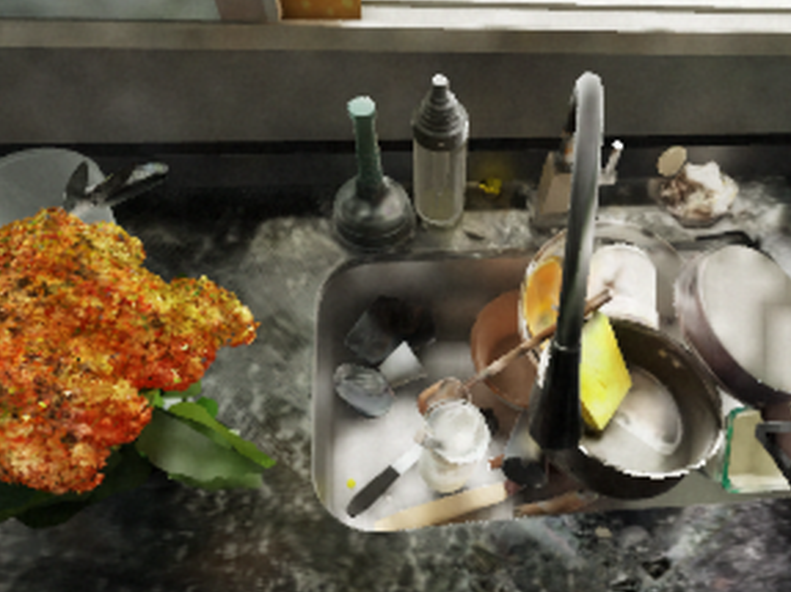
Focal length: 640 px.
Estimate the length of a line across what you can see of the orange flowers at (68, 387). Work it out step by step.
Physical span ≈ 22.2 cm
Endpoints: (37, 214), (90, 504)
Apparent span = sqrt((90 - 37)^2 + (504 - 214)^2) = 295 px
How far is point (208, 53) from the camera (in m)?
0.628
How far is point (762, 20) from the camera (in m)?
0.695
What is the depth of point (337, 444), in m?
0.749
